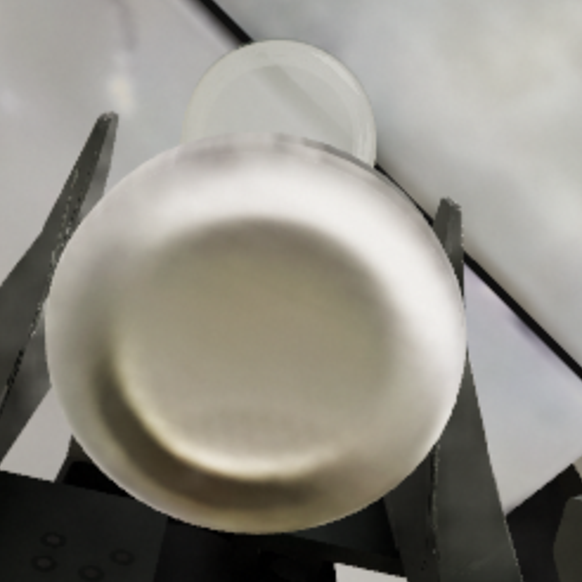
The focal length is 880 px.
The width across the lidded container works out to 63 millimeters.
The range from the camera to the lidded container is 131 millimeters.
